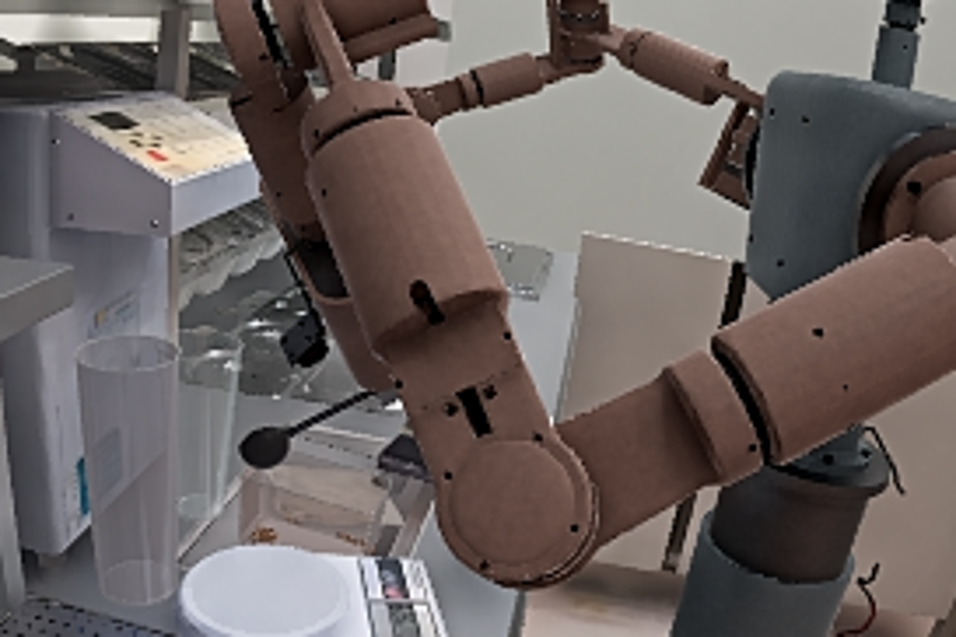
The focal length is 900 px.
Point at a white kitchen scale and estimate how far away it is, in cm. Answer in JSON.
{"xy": [365, 624], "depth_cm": 72.7}
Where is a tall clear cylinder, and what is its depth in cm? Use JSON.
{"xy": [127, 404], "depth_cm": 65.5}
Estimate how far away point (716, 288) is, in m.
1.787
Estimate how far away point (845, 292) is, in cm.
38.8
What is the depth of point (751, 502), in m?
0.851
